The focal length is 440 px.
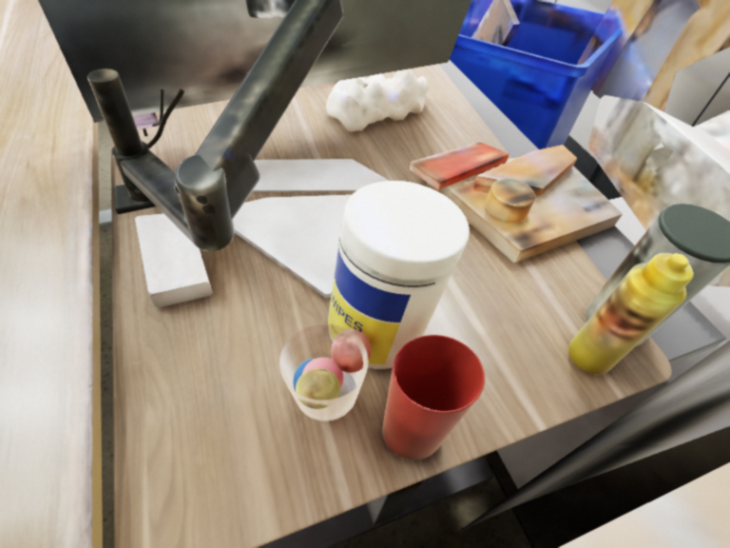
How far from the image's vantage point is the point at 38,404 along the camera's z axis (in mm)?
450

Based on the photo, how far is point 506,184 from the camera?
689 mm

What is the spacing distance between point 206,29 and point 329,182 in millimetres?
279

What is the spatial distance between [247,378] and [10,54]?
2.820 ft

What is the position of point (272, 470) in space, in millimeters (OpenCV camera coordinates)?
(-96, 204, 462)

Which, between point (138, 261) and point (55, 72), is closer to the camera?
point (138, 261)

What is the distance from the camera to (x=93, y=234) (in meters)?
0.601

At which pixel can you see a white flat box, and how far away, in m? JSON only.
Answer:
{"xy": [186, 278], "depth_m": 0.572}

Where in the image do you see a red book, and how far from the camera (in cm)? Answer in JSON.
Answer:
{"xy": [478, 157], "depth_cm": 76.0}

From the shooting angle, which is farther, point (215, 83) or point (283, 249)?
point (215, 83)

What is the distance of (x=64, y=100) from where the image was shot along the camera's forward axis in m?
0.789

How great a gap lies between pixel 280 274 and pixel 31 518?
36.3cm

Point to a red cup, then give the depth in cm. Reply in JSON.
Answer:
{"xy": [422, 378], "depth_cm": 47.7}

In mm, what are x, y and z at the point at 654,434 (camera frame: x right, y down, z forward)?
(596, 330, 916)

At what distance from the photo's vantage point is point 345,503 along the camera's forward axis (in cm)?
44.8

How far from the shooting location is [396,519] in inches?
46.86

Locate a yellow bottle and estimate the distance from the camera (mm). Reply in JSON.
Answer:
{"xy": [661, 291], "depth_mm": 440}

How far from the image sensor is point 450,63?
1.073 m

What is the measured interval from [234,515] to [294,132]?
0.648 m

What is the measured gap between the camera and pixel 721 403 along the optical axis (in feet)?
2.887

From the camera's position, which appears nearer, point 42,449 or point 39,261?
point 42,449
